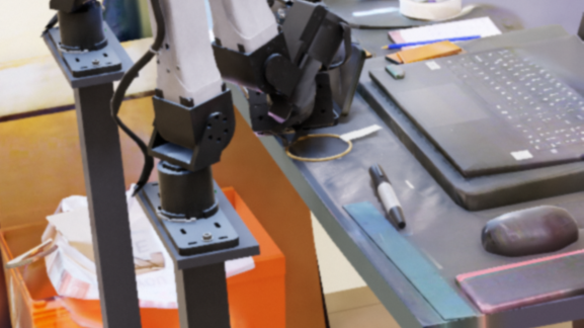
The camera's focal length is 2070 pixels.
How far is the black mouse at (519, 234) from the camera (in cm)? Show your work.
Real size ≈ 10.4 cm
Edges: (481, 242), (576, 223)
Apparent size = √((576 - 481)² + (242 - 223)²) = 97 px
Depth = focal length · real size / apparent size = 2070 · 10.4 / 97 = 221.9 cm
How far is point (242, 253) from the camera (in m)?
2.296
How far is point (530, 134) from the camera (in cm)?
243.8
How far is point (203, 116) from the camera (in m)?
2.301
